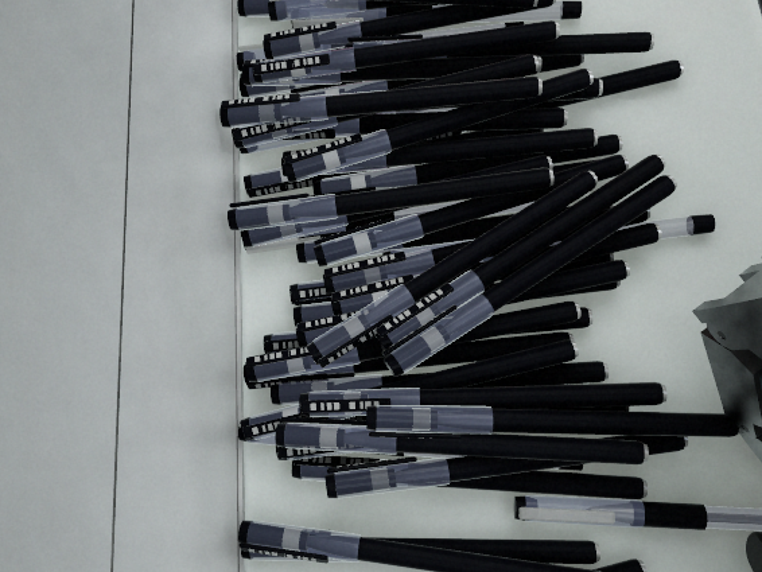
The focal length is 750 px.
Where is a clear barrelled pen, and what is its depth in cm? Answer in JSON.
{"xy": [656, 513], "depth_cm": 30.3}
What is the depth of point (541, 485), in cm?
31.3
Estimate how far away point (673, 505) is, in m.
0.305
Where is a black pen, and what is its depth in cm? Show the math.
Pixel: (589, 392)
Endpoints: (299, 404), (666, 391)
Span in the image = sqrt((666 - 299)**2 + (404 - 391)**2) = 367 px
Physical span ~ 14.9 cm
Distance = focal length * physical span / span in the image = 750 * 14.9 / 367 = 30.4 cm
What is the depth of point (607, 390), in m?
0.302
